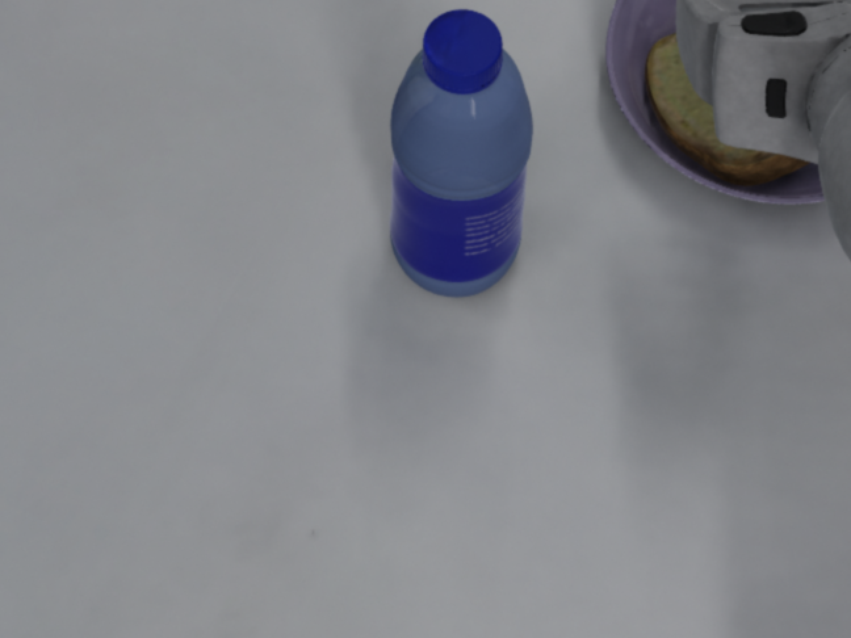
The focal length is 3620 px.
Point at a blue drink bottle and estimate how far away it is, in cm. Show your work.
Pixel: (472, 233)
Edge pixels: (391, 173), (526, 173)
Size in the image = 526 - 391 = 135 px
Real size ≈ 7.1 cm
Depth = focal length * real size / size in the image = 3620 * 7.1 / 135 = 190.4 cm
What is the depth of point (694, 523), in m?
1.906
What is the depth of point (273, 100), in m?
2.034
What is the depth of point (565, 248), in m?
1.987
